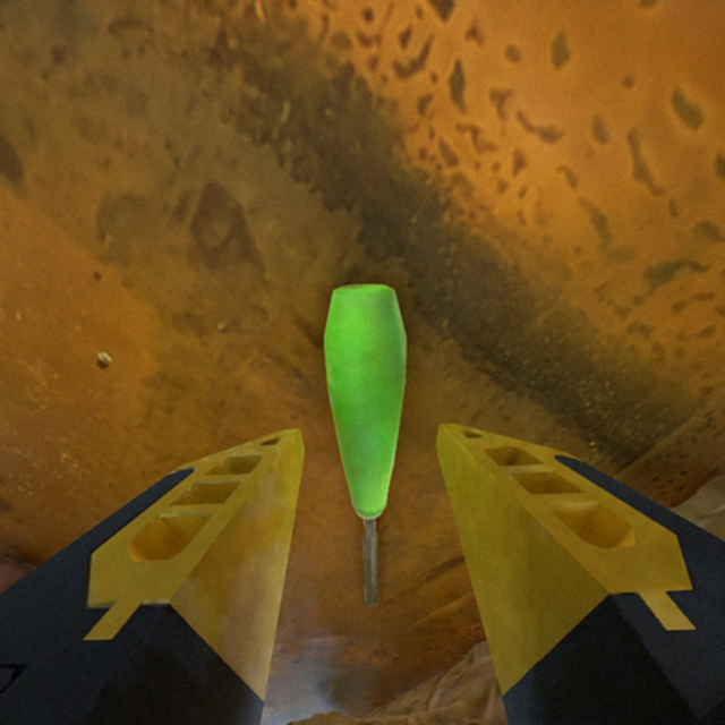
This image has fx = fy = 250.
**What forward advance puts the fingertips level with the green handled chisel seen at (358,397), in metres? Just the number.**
0.006

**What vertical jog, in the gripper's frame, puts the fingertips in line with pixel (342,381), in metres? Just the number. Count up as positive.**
0.020

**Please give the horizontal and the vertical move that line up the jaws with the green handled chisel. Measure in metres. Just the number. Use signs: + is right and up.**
(-0.004, 0.014)

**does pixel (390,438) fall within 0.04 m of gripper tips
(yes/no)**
yes

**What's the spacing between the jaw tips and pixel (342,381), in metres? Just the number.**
0.024

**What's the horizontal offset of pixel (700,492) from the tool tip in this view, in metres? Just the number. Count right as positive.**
0.196

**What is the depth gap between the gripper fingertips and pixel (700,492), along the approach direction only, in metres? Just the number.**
0.017

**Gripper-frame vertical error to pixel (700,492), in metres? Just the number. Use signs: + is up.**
-0.066

